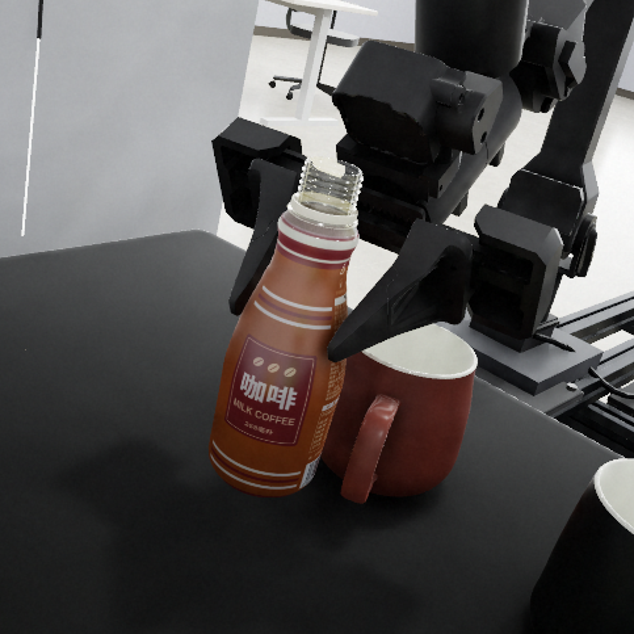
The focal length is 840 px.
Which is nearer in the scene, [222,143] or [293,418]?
[293,418]

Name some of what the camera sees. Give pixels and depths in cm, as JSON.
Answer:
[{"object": "brown coffee bottle", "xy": [286, 378], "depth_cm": 38.2}, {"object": "black wire", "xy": [618, 393], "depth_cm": 85.2}, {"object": "black mug", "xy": [588, 609], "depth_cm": 38.6}]

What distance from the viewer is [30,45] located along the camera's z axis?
0.678 meters

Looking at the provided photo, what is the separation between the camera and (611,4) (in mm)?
675

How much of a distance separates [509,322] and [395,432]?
0.100 metres

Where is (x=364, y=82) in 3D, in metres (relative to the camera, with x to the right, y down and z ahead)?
(0.021, -0.106, 0.381)

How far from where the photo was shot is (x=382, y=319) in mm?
390

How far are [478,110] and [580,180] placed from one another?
38.3cm

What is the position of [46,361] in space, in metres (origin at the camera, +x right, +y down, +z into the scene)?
(-0.182, 0.030, 0.563)

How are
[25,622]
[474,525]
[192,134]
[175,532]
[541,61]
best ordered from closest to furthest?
[25,622], [175,532], [541,61], [474,525], [192,134]

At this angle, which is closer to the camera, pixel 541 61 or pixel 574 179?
pixel 541 61

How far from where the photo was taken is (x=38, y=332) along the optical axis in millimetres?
596

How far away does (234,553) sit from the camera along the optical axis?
433mm

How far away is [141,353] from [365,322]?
0.266 meters

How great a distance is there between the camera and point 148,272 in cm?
73.5

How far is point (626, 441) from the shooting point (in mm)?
831

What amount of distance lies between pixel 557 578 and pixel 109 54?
573mm

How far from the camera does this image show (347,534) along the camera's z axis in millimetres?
467
